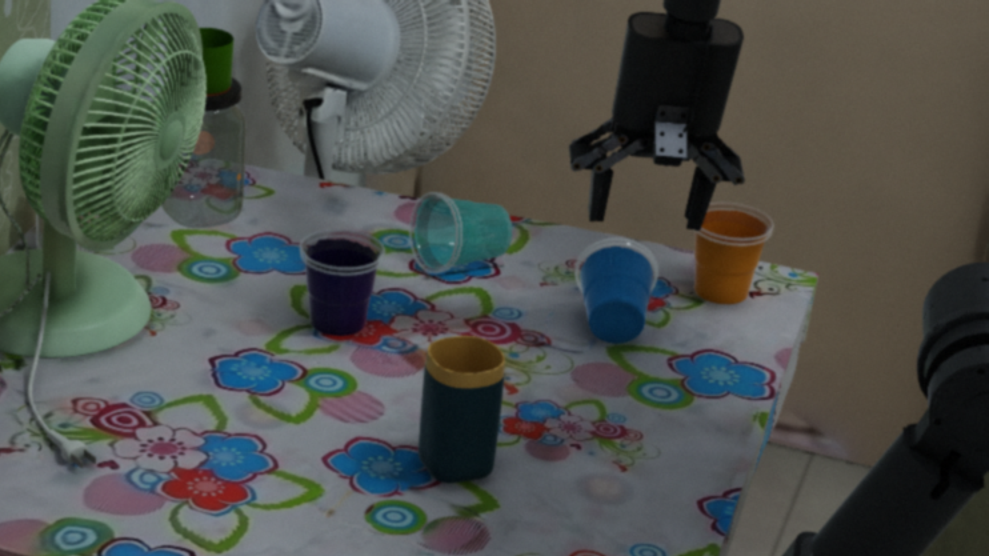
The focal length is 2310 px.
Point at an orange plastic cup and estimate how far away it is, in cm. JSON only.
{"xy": [745, 226], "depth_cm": 222.5}
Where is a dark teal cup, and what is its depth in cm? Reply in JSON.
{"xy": [472, 379], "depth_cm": 185.8}
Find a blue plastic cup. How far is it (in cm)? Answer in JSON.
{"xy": [616, 310], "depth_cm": 211.0}
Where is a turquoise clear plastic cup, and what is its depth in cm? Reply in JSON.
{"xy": [469, 224], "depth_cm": 220.8}
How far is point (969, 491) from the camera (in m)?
1.123
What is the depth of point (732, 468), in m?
1.959
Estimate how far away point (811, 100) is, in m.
3.125
